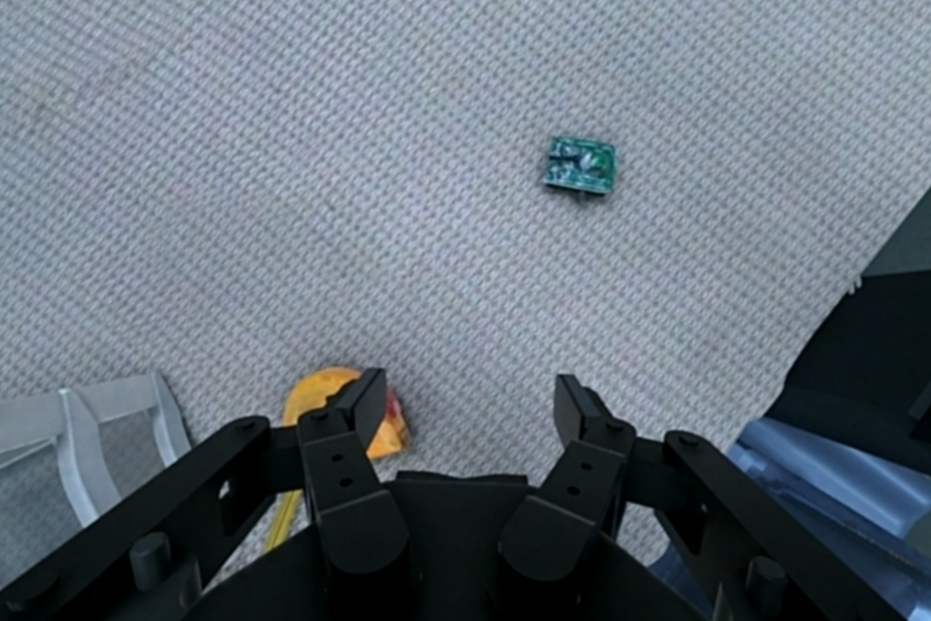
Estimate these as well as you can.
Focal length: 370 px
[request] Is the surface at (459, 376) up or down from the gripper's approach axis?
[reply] down
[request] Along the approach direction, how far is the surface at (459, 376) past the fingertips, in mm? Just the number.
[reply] 120
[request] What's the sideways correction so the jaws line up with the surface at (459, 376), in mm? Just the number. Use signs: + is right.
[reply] -12
